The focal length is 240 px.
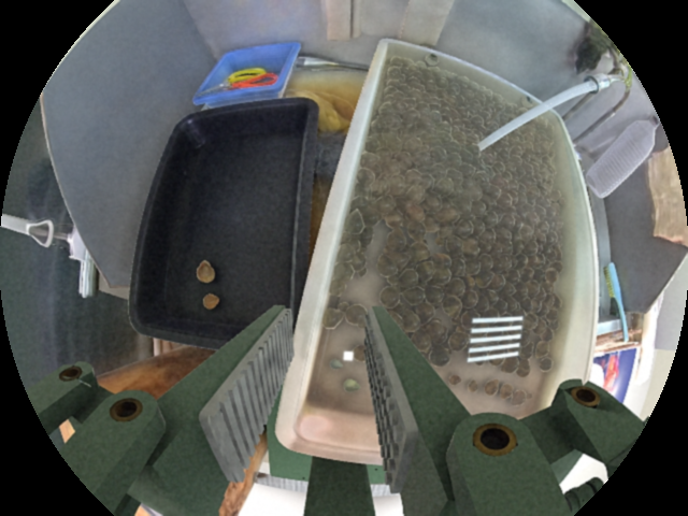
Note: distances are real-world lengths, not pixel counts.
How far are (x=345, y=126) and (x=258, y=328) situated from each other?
340 mm

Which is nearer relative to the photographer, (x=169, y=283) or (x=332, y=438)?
(x=332, y=438)

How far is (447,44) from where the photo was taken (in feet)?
0.954

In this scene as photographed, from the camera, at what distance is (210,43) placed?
0.294 meters

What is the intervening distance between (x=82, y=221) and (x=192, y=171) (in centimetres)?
20.0

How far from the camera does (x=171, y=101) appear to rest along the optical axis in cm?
27.9

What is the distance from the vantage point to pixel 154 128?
0.860 feet

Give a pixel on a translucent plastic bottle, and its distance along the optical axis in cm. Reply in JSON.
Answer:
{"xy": [601, 178], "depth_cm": 34.9}

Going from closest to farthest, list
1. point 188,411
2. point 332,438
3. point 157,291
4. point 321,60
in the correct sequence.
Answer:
point 188,411 → point 332,438 → point 157,291 → point 321,60

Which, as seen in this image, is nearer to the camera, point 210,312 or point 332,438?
point 332,438

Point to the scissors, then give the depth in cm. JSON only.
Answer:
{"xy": [255, 77], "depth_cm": 35.0}

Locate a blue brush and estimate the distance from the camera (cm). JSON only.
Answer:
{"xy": [612, 280], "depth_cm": 35.0}

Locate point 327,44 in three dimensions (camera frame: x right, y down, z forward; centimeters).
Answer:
(-3.3, -42.0, 33.5)

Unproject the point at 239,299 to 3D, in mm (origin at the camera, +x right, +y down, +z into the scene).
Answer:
(-133, 53, 279)

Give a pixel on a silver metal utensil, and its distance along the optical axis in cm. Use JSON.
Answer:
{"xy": [307, 61], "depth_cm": 36.5}

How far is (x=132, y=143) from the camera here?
0.742 feet

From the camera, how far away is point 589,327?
20.2cm

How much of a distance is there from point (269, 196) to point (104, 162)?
25.5 centimetres

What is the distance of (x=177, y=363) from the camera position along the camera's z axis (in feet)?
2.173

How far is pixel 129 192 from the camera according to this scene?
0.806 feet

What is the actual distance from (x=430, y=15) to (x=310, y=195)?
1.272ft
